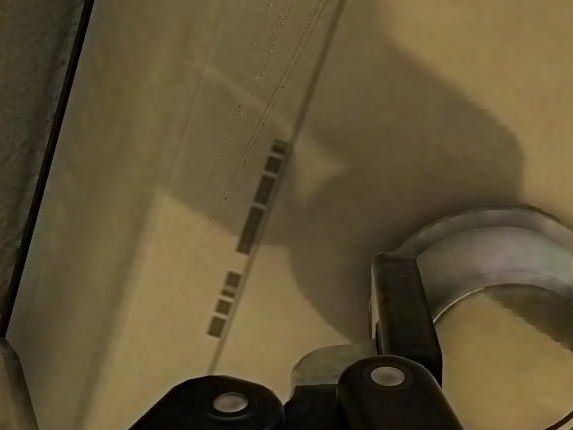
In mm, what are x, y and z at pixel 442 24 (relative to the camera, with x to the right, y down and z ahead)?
(25, -31, 166)

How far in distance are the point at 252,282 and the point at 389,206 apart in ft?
0.09

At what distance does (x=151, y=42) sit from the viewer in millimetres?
188

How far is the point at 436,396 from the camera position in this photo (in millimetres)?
116

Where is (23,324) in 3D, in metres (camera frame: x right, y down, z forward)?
(-0.060, 0.025, 0.240)

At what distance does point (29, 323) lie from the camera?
23.7cm

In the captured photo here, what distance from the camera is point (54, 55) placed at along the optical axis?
0.721 ft

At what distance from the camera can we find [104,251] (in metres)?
0.20

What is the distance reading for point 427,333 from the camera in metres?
0.14

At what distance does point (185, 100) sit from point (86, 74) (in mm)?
54

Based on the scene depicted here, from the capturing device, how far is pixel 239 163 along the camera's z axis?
176mm

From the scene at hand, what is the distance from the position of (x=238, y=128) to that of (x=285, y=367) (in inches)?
1.83

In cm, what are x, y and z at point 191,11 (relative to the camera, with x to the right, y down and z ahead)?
(-1.6, -3.4, 17.1)

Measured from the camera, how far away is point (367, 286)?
18.4 cm

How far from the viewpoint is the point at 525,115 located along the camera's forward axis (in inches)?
6.74

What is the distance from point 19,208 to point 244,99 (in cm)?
8.3
